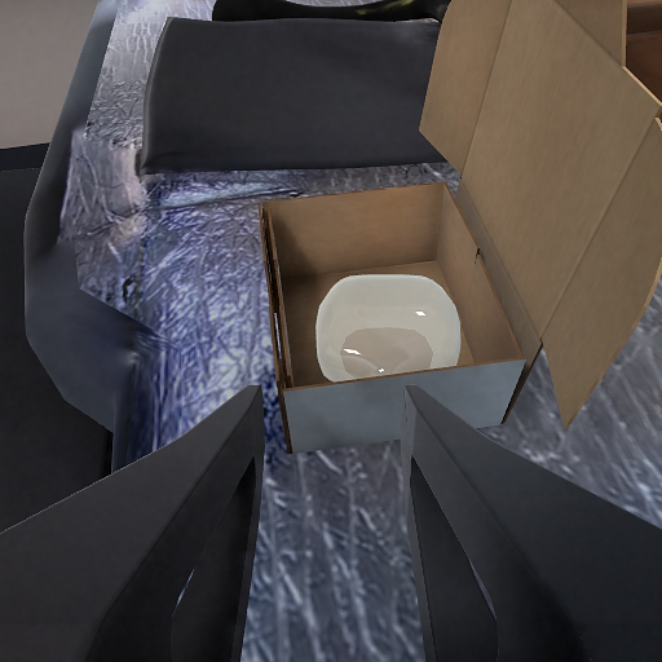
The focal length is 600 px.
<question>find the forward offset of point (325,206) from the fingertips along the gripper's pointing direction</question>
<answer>Looks like 0.079 meters.</answer>
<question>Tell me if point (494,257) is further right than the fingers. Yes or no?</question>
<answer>Yes</answer>
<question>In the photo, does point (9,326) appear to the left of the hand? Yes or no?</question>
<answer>Yes</answer>
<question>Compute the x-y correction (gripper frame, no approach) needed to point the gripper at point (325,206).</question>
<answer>You'd move 0.002 meters left and 0.016 meters up.</answer>
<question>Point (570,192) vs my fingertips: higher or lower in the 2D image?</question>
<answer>In the 2D image, point (570,192) appears higher than the fingertips.</answer>
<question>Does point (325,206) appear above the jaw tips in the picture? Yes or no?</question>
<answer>Yes.</answer>
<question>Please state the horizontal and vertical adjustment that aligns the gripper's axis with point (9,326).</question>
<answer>You'd move 0.201 meters left and 0.111 meters down.</answer>
